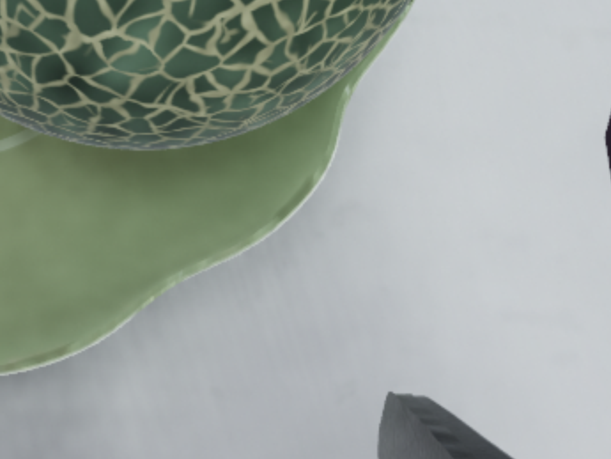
Input: Roughly how far is the spot at column 75, row 245 from the spot at column 305, row 403 in the actual scene? (in centimeters) Return JSON.
Output: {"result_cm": 7.1}
Input: In this image, which is closer: the spot at column 243, row 222 or the spot at column 383, row 252? Return JSON.
Output: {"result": "spot at column 243, row 222"}
Input: How far back from the lens is the spot at column 75, row 245? (in centimeters) Return JSON.
Output: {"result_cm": 25.6}
Input: For this image, determine the depth of the spot at column 305, row 403. (in centimeters) Return JSON.
Output: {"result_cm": 27.6}
Input: Estimate how far from the lens the spot at column 284, row 435 is. (in centimeters) Return JSON.
Output: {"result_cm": 27.3}
Input: The spot at column 588, row 373: less than 13 cm from camera? Return JSON.
Output: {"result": false}
Input: What distance is there between the spot at column 243, row 222 and the spot at column 197, row 427? (in centimeters) Return JSON.
Output: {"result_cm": 6.7}
